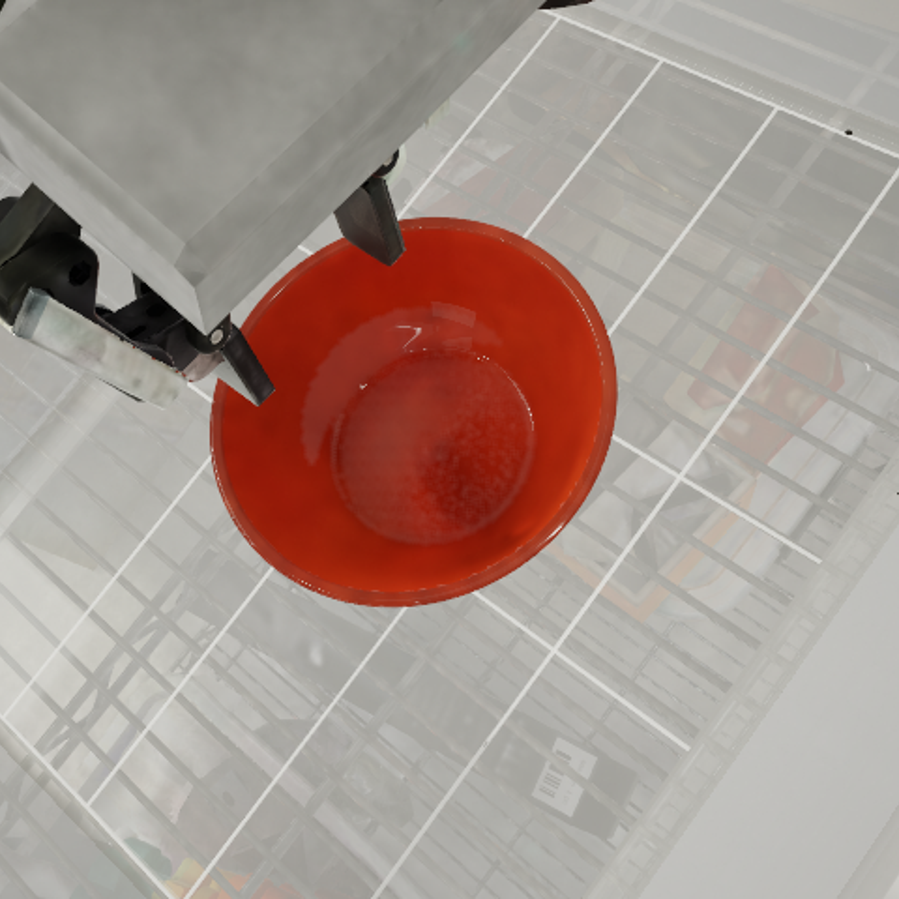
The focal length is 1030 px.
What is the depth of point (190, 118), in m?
0.114
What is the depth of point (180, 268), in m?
0.112
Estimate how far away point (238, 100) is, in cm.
11.5
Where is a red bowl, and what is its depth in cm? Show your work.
Position in the image: (375, 448)
Endpoints: (209, 412), (616, 412)
Size in the image = 616 − 209 = 407 px
Physical size ≈ 15.9 cm
Distance from the camera = focal length × physical size / size in the image = 1030 × 15.9 / 407 = 40.2 cm
